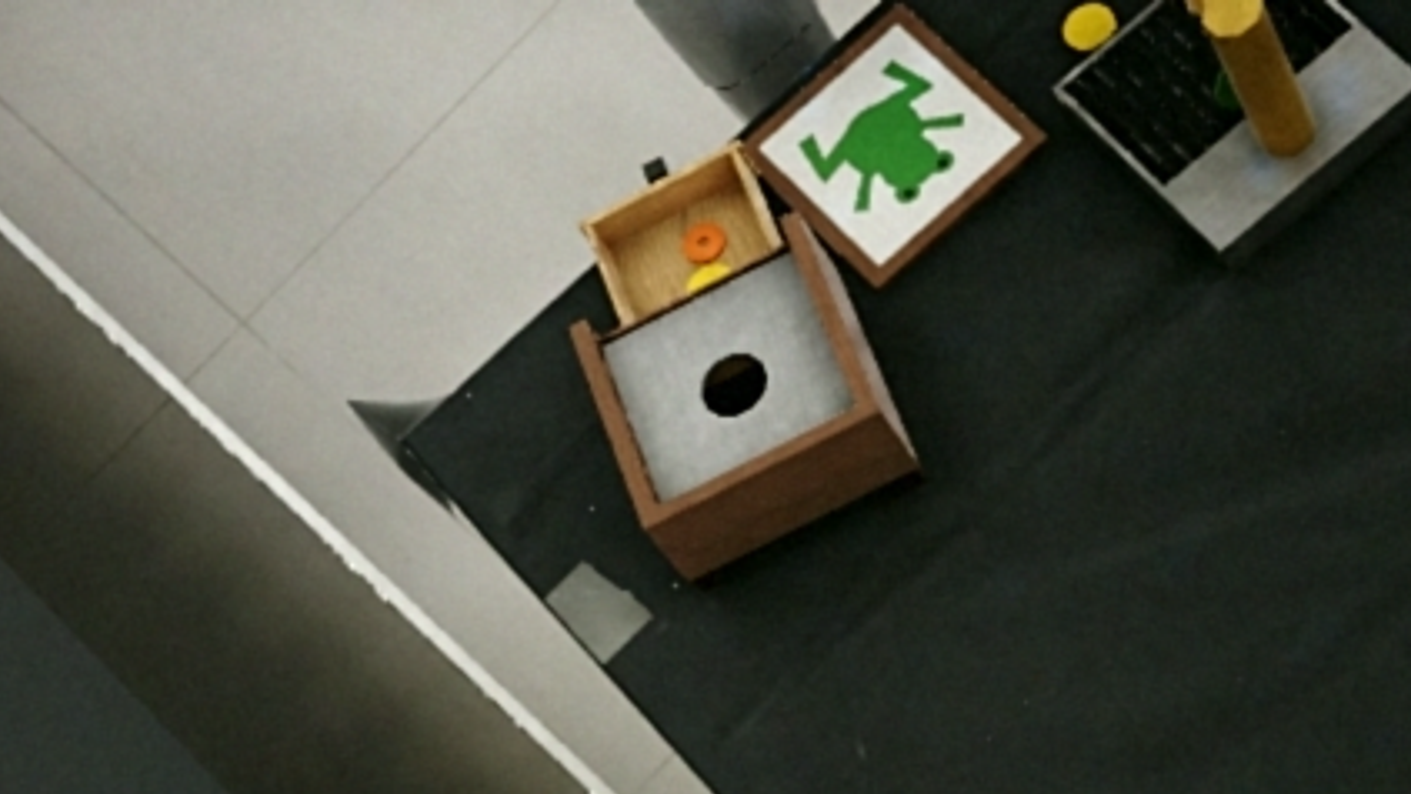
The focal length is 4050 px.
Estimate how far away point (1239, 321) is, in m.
2.210
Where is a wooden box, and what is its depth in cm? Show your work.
Pixel: (815, 452)
Edge pixels: (597, 409), (850, 302)
Size in pixels = √((850 − 597)² + (409 − 302)²) = 275 px
Real size ≈ 15.1 cm
Distance = focal length × real size ÷ size in pixels = 4050 × 15.1 ÷ 275 = 222.4 cm
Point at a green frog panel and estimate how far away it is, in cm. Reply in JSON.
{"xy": [878, 205], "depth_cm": 232.5}
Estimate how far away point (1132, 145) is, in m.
2.283
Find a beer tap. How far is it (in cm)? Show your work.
Pixel: (1352, 108)
Edge pixels: (1139, 183), (1343, 10)
Size in pixels = √((1343 − 1139)² + (183 − 10)²) = 267 px
Real size ≈ 14.9 cm
Distance = focal length × real size ÷ size in pixels = 4050 × 14.9 ÷ 267 = 226.0 cm
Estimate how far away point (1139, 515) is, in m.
2.184
